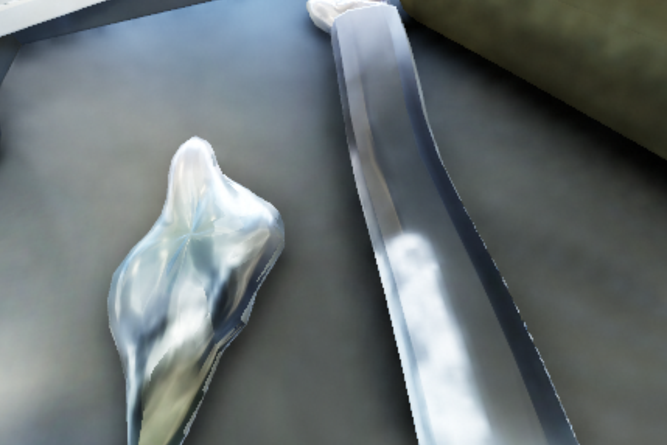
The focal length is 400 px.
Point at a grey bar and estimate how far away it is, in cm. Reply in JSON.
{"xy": [509, 392], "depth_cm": 5.7}
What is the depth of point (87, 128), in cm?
13.7
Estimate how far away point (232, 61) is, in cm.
14.3
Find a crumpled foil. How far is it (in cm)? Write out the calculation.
Position in the image: (188, 302)
Endpoints: (111, 280), (231, 342)
Size in pixels = √((231 - 111)² + (342 - 280)²) = 135 px
Real size ≈ 3.0 cm
Depth = focal length · real size / size in pixels = 400 · 3.0 / 135 = 8.9 cm
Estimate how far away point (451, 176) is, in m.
0.100
